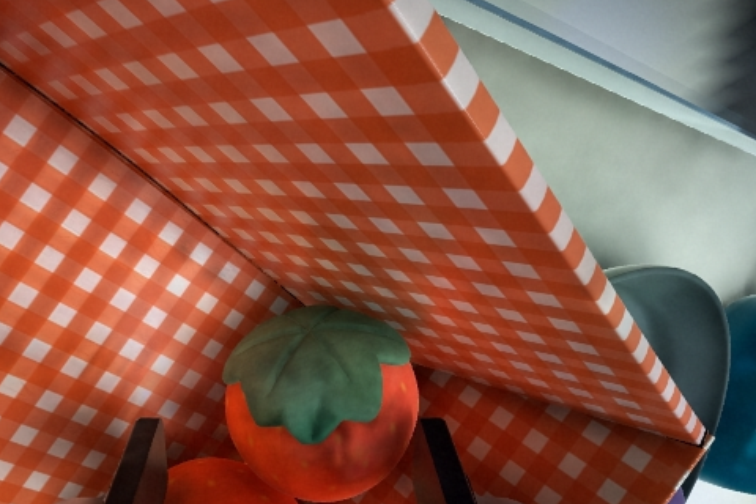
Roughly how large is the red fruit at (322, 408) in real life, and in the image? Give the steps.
Actual size ≈ 5.1 cm
Endpoints: (301, 307), (342, 499)
Size in the image = sqrt((342 - 301)^2 + (499 - 307)^2) = 196 px
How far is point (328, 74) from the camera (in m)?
0.075
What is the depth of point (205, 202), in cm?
14.7
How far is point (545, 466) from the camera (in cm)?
16.6
